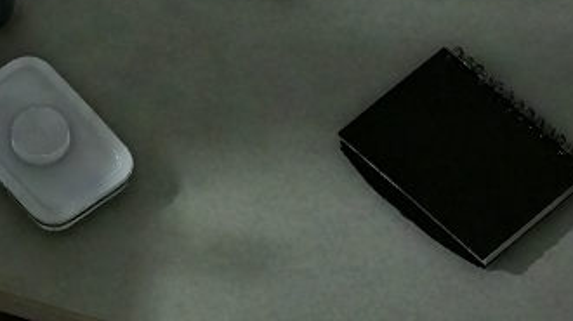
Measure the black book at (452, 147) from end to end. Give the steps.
True size: about 18.2 cm
Edge pixels: (389, 92), (538, 223)
Size in the image = sqrt((538 - 389)^2 + (223 - 92)^2) = 198 px
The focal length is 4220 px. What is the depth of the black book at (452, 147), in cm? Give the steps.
Distance = focal length * true size / size in the image = 4220 * 18.2 / 198 = 387.9 cm
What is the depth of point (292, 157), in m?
3.734
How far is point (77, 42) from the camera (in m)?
3.806
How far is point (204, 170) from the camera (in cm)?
372.8
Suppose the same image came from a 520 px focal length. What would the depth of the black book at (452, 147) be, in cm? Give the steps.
Distance = focal length * true size / size in the image = 520 * 18.2 / 198 = 47.8 cm
